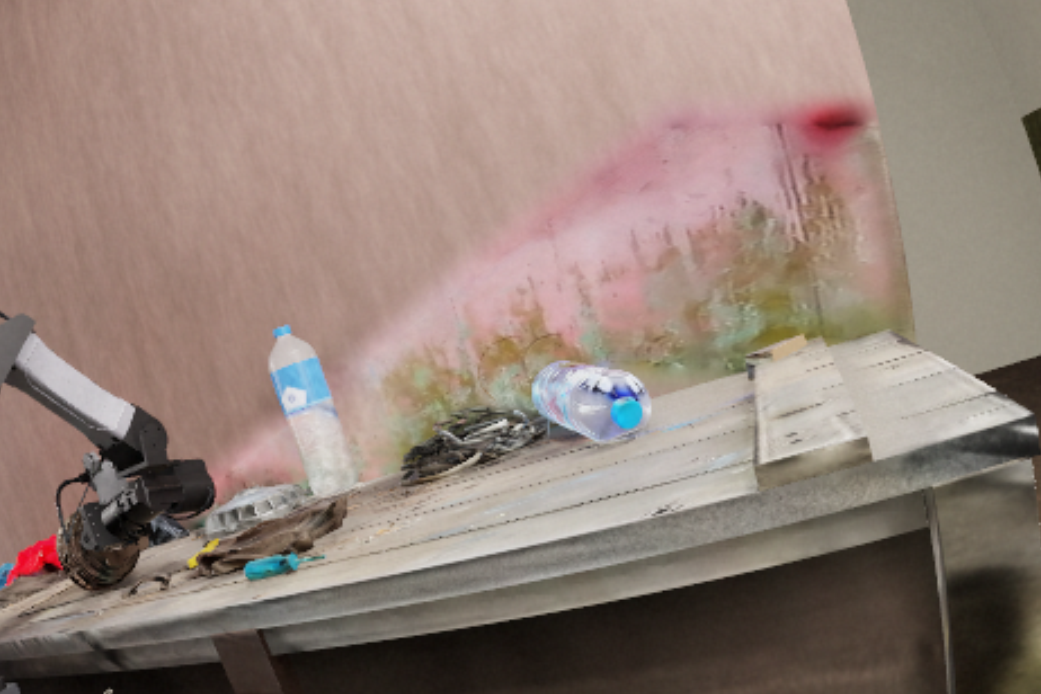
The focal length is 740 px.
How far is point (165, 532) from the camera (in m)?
1.479
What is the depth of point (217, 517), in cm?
124.3
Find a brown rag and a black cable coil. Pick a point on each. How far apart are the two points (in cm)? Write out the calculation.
Brown rag: pixel (287, 532), depth: about 88.1 cm
Black cable coil: pixel (535, 429), depth: about 106.2 cm
Offset across the image: about 35.1 cm
Depth offset = 106.2 - 88.1 = 18.1 cm
Straight-line distance = sqrt(offset across the image^2 + depth offset^2) = sqrt(35.1^2 + 18.1^2) = 39.5 cm
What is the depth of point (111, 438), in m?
0.899
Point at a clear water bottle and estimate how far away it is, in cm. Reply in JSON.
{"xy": [294, 381], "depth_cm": 124.3}
